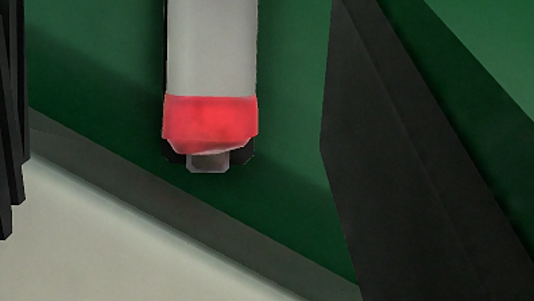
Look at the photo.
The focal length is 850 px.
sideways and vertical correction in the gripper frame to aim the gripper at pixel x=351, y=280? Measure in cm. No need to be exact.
Right by 3cm / down by 8cm

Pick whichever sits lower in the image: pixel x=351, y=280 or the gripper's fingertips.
Pixel x=351, y=280

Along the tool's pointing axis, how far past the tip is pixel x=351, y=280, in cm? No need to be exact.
Approx. 7cm

